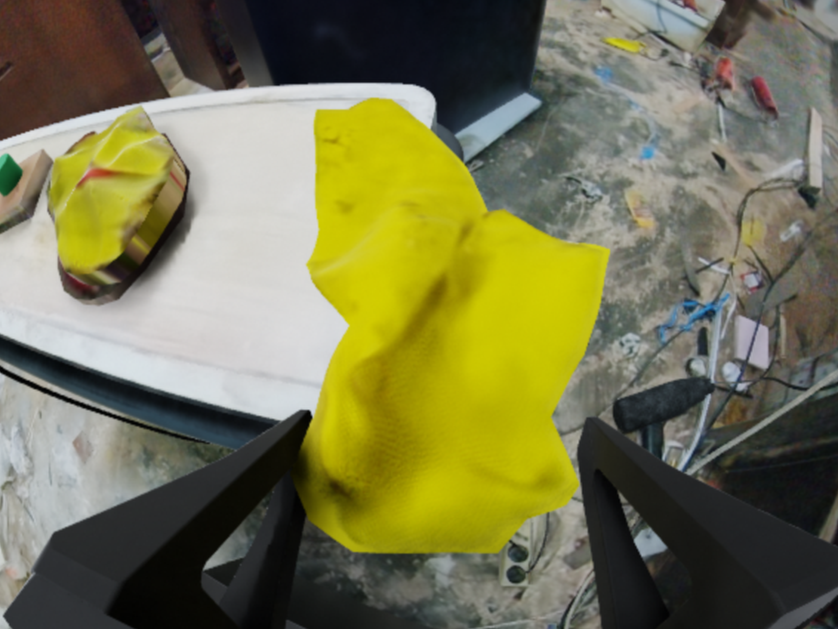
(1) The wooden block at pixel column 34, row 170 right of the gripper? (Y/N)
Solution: N
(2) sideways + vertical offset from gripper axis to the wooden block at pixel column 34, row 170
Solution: 349 millimetres left, 89 millimetres up
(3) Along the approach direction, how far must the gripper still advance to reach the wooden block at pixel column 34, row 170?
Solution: 154 millimetres
